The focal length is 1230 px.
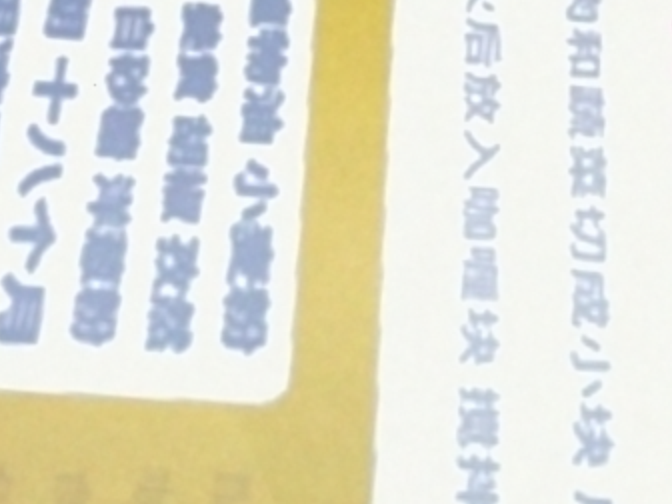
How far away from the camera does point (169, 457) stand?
0.092 m

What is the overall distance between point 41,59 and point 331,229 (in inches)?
1.14

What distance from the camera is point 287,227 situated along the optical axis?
9.9 cm

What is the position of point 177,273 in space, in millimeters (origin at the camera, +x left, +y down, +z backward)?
(12, 2, -98)

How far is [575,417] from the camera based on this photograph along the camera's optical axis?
0.090 meters

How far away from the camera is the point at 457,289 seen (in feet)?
0.313

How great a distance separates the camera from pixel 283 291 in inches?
3.81

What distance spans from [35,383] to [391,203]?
3.0 centimetres

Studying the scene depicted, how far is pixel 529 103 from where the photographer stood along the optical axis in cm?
10.1

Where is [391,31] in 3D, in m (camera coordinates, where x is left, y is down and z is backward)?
(-0.005, -0.019, -0.105)

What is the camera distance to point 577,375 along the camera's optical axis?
92 millimetres

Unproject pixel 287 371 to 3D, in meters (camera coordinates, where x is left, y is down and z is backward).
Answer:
(0.004, 0.009, -0.094)

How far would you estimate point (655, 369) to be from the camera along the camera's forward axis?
91mm

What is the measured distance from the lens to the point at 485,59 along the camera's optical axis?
10.3 cm
